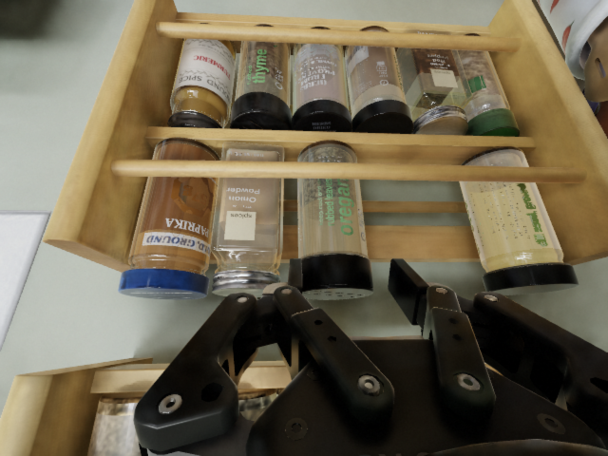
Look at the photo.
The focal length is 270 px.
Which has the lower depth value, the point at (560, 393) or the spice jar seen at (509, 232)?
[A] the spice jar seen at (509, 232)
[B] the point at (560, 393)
B
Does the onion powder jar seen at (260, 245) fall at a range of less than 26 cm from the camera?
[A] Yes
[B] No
A
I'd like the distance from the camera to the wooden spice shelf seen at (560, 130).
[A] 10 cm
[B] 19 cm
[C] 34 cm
B
